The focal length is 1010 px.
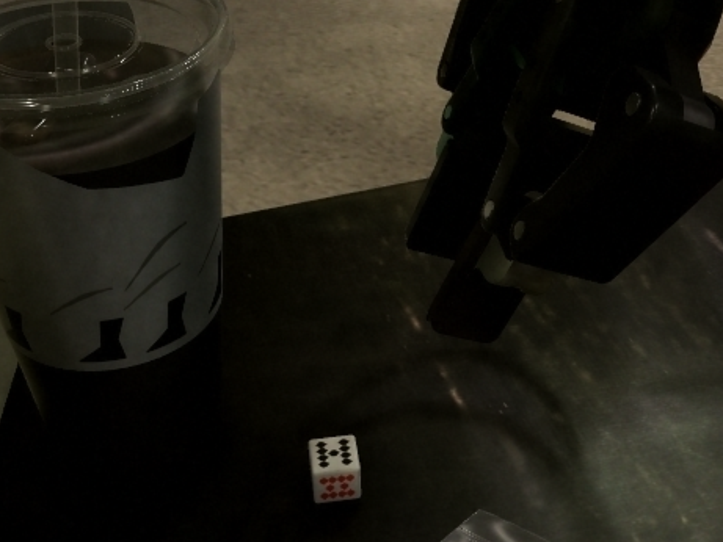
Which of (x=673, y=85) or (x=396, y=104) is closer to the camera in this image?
(x=673, y=85)

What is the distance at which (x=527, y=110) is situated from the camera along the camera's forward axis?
24.8cm

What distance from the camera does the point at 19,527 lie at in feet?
1.122

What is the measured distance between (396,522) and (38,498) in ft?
0.398

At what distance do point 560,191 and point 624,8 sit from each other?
0.044 meters

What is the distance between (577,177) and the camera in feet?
0.735

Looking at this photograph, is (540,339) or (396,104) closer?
(540,339)

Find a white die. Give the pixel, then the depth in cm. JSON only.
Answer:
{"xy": [331, 467], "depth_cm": 33.4}

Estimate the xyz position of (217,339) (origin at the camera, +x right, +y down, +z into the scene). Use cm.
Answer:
(-4.7, 2.2, 33.7)

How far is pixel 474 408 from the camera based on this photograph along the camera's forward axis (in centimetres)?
37.8

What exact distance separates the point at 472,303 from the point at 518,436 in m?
0.101

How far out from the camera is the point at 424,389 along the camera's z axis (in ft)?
1.270

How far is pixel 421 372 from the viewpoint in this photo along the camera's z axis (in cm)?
39.5

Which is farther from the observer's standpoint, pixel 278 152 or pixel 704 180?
pixel 278 152

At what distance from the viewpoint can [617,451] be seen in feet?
1.177

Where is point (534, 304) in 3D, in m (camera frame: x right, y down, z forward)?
(0.073, 0.014, 0.426)

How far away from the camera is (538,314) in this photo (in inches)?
16.56
